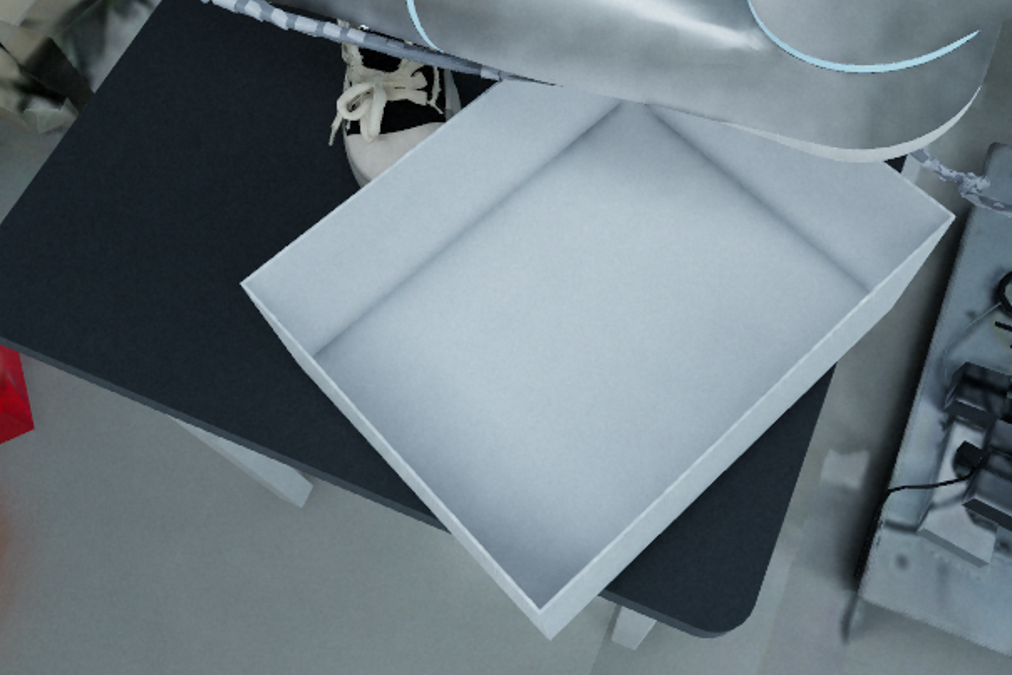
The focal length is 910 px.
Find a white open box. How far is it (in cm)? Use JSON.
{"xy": [630, 310], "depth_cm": 72.3}
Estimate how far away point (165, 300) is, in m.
0.751
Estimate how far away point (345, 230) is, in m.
0.633
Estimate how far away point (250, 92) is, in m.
0.824
